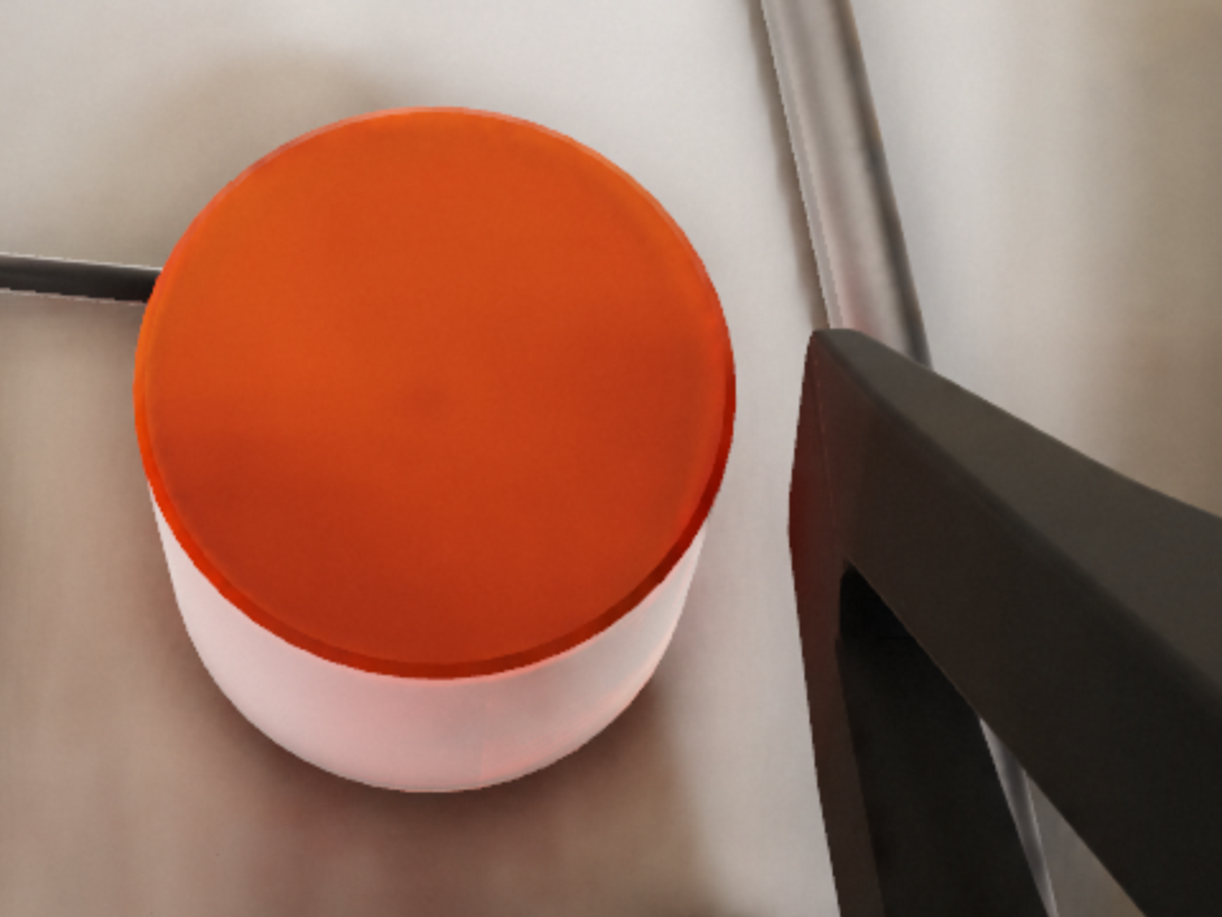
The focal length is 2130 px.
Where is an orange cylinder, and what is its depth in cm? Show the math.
Position in the image: (390, 528)
Opposite edges: (155, 517), (735, 372)
Size in the image = sqrt((735 - 155)**2 + (517 - 372)**2) = 598 px
Real size ~ 3.2 cm
Depth = focal length * real size / size in the image = 2130 * 3.2 / 598 = 11.4 cm
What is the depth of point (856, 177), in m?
0.15
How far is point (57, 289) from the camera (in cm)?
15.1
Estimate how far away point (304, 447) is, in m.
0.11
